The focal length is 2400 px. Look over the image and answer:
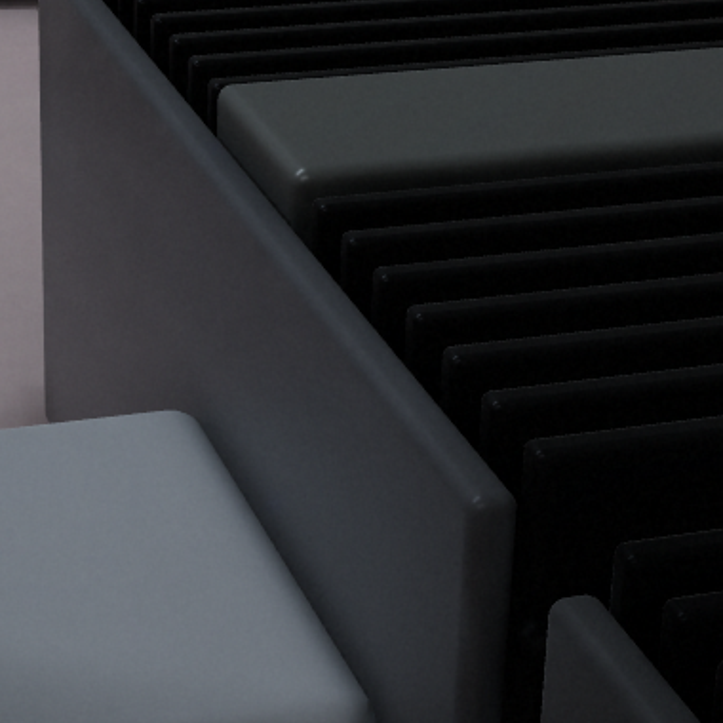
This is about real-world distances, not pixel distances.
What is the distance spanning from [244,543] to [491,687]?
1.42 inches

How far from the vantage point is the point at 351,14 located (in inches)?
8.31

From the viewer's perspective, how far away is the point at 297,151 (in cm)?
17.4

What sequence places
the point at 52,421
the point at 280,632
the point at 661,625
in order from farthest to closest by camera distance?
the point at 52,421 → the point at 280,632 → the point at 661,625

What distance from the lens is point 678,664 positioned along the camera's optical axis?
0.120 meters

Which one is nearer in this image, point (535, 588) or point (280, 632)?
point (535, 588)

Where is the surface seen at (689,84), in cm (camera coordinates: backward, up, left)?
(-19.1, 2.2, -2.6)

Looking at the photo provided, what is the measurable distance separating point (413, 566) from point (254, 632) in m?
0.020

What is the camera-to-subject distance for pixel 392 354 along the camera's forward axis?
15.1cm

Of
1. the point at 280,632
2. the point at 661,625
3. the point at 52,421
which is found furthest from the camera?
the point at 52,421

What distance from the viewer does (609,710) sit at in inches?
4.66

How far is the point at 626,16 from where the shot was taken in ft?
0.700

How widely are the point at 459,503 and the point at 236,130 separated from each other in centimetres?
5.6

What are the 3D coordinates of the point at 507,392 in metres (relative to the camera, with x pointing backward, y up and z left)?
(-0.141, -0.002, -0.008)

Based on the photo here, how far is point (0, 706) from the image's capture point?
15.1 centimetres

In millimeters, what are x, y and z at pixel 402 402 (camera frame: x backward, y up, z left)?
(-145, -2, -2)

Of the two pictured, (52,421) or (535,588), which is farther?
(52,421)

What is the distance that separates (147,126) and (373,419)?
56 mm

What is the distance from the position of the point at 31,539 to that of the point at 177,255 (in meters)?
0.031

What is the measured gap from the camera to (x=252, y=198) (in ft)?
0.572

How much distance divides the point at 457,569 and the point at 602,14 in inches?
3.47

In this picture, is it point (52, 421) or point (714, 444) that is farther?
point (52, 421)

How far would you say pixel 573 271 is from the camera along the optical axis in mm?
160
